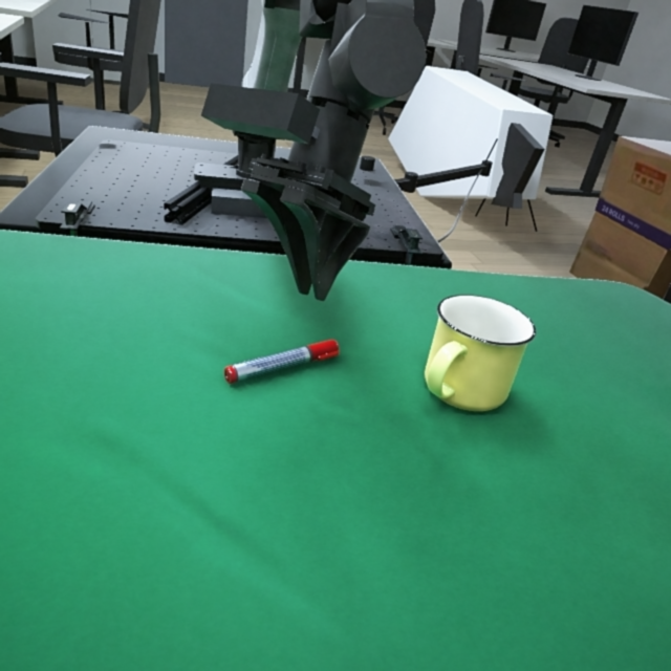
Query: The red marker cap near (322,350) and the spot at pixel (553,542): which one is nearer to the camera?
Result: spot at pixel (553,542)
Query: How far away does the spot at pixel (567,647) sit from the point where this was shot? Give it in millimetres.
Result: 373
Query: Which one is less deep in the scene, the spot at pixel (181,394) or the spot at pixel (279,329)?
Result: spot at pixel (181,394)
Query: From the camera, how far is the spot at pixel (531,434)? Give it in millimetres.
Result: 560
Query: The spot at pixel (181,394) to the yellow mug near (495,338), how far? Give it in millimetres.
Result: 322
Query: What's the range from the camera to the yellow mug near (495,338)? Give it in millimetres.
Result: 610
Query: Which of the spot at pixel (202,489) and the spot at pixel (609,396) is at the front, depth-wise?
Result: spot at pixel (202,489)
Query: Please estimate how far the spot at pixel (609,396) lies from the red marker cap near (322,350). Give it in millimetres.
Result: 319
